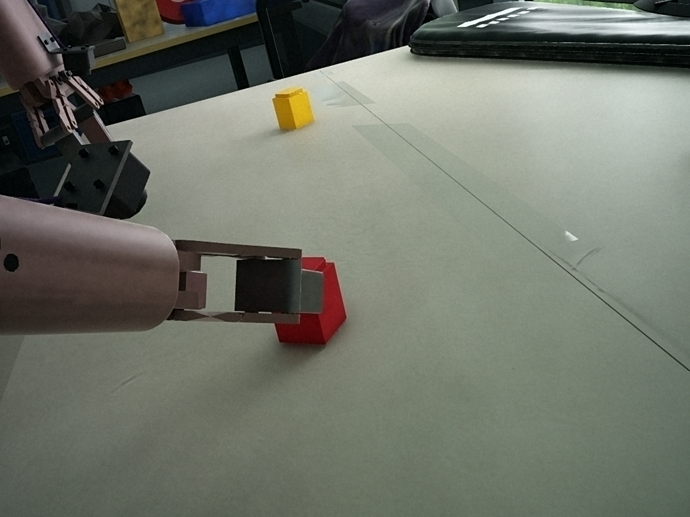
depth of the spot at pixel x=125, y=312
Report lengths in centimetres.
26.3 cm
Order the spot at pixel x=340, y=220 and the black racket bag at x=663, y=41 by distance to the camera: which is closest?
the spot at pixel x=340, y=220
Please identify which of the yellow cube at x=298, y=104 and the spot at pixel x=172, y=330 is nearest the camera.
the spot at pixel x=172, y=330
